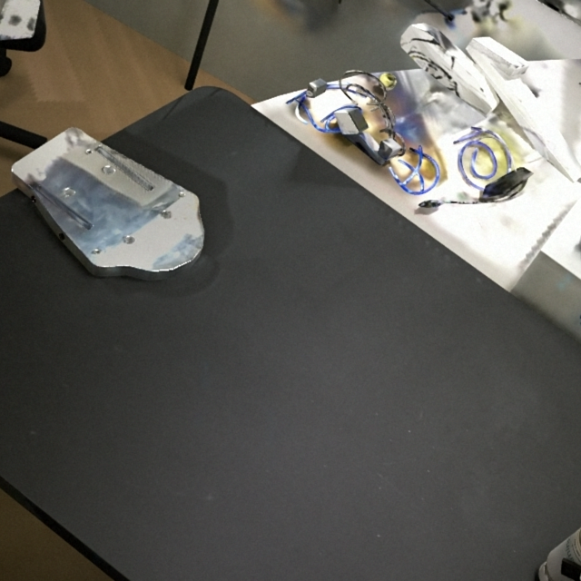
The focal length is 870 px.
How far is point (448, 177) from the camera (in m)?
1.483
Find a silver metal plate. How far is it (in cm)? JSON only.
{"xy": [85, 190], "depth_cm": 111.1}
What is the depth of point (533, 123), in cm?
162.2
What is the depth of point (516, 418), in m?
1.165
